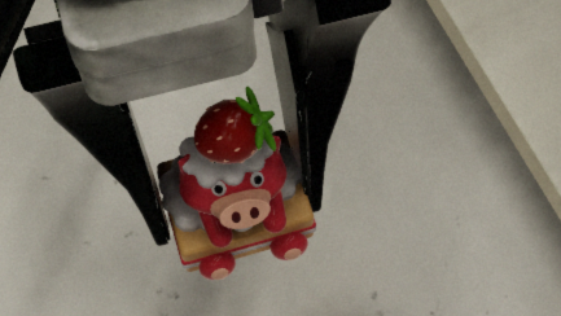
What's the camera depth reading for the surface at (435, 187)? Reply in plain English. The estimated depth of the surface at (435, 187) from the camera is 554 mm.
What distance separates the surface at (445, 240) from the camera? Reply in plain English. The distance from the camera to the surface at (445, 240) is 544 mm.
For this photo, is the surface at (294, 33) or the surface at (399, 312) closer to the camera? Reply in plain English. Between the surface at (399, 312) and the surface at (294, 33), the nearer to the camera turns out to be the surface at (294, 33).
Of the surface at (101, 75) and the surface at (477, 27), is the latter farther from the camera? (yes/no) yes
how about the surface at (259, 31), is it farther than 1400 mm from the camera
(yes/no) no
Q: distance between the surface at (477, 27) and the surface at (101, 75)? Reply in plain English. A string stretched from the surface at (477, 27) to the surface at (101, 75) would measure 304 mm.
